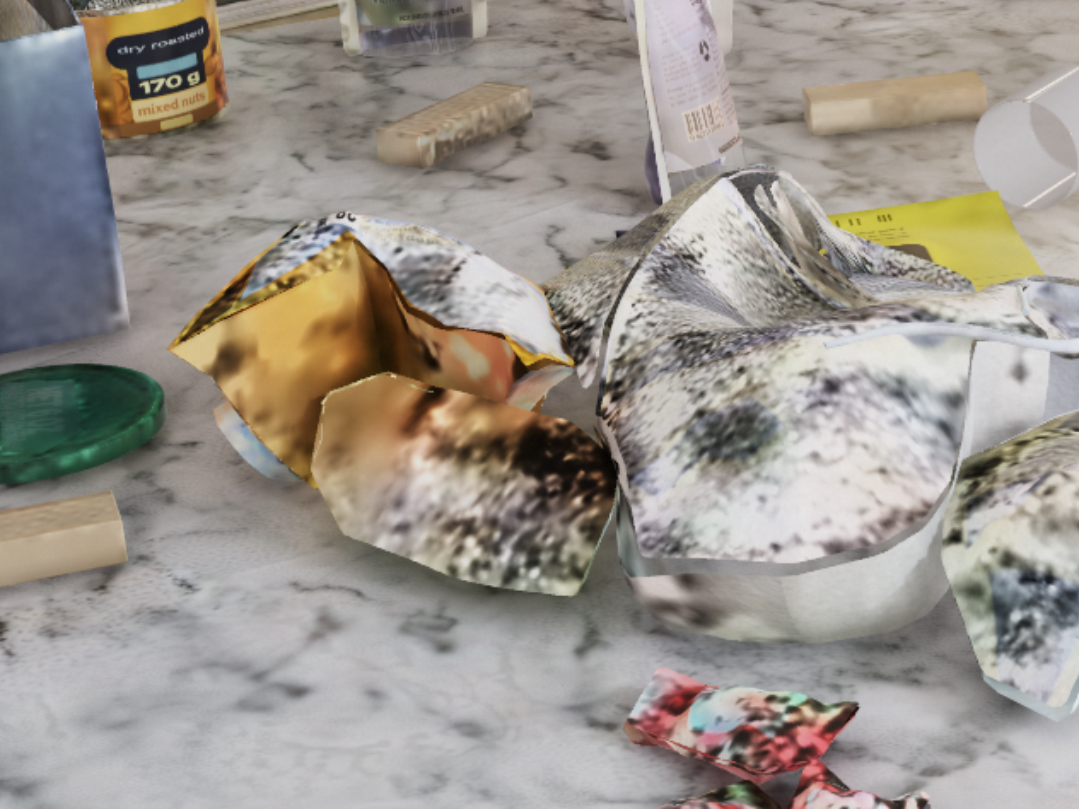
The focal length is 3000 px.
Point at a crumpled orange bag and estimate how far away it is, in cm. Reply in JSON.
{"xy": [321, 359], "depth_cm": 94.3}
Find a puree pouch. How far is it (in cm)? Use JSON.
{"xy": [671, 82], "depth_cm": 118.6}
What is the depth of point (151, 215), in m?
1.246
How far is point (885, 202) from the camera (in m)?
1.193
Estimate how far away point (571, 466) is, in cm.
88.7
